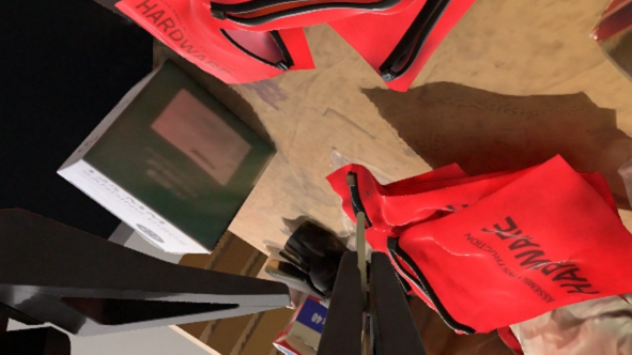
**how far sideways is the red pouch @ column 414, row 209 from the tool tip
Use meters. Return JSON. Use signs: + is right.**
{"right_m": 0.045}

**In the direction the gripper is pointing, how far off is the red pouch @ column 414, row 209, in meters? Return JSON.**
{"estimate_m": 0.165}

